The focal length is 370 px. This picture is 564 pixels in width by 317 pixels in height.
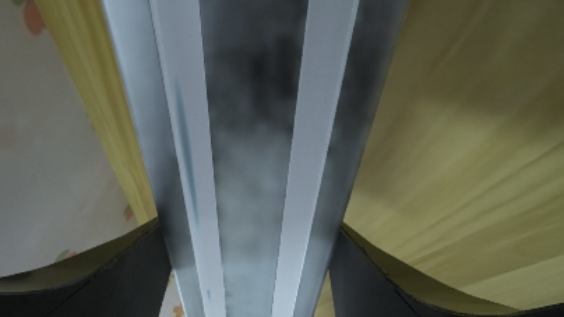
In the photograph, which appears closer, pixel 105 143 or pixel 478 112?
pixel 478 112

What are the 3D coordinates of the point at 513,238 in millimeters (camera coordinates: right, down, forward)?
(138, 48, 222)

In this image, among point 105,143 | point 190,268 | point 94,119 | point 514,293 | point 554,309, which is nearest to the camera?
point 554,309

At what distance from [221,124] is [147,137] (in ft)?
0.07

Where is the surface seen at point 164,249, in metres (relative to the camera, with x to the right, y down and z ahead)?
(-0.041, 0.031, 0.125)

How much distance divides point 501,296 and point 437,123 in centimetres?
17.0

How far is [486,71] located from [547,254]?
0.431 feet

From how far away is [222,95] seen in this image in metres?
0.08

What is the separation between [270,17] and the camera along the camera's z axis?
72 mm

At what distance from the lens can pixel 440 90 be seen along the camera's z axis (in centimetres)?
17.3

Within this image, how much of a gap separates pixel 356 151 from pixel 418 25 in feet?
0.29

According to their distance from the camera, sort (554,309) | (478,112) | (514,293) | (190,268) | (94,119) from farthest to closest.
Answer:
(94,119), (514,293), (478,112), (190,268), (554,309)

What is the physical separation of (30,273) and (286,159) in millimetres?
63

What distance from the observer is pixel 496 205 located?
209mm

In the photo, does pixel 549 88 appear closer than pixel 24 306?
No

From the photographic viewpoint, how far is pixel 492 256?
244mm

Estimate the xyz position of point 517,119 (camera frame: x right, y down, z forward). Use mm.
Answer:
(104, -17, 165)

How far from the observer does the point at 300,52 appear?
0.251ft

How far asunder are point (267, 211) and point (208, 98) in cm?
4.3

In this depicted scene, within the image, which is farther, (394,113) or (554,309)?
(394,113)

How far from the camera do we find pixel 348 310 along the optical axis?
11.3 cm

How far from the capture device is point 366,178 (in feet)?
0.82

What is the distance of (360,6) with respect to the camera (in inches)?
2.76
